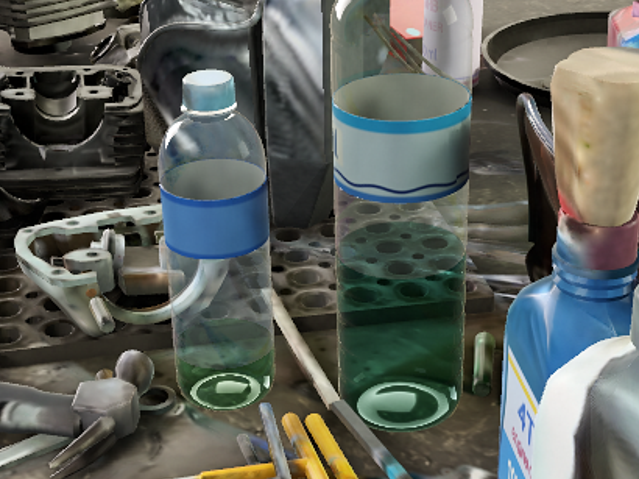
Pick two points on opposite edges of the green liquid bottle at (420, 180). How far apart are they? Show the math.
Real span ≈ 7.6 cm
Endpoints: (333, 183), (469, 179)
Span in pixels = √((469 - 333)² + (183 - 179)²) = 136 px
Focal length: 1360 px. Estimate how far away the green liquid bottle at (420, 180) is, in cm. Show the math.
Depth = focal length · real span / span in pixels = 1360 · 7.6 / 136 = 76.0 cm
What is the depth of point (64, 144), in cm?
109.2
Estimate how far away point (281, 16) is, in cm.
93.0
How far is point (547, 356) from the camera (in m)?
0.61
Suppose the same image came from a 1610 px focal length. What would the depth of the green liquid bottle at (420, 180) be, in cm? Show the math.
Depth = focal length · real span / span in pixels = 1610 · 7.6 / 136 = 90.0 cm
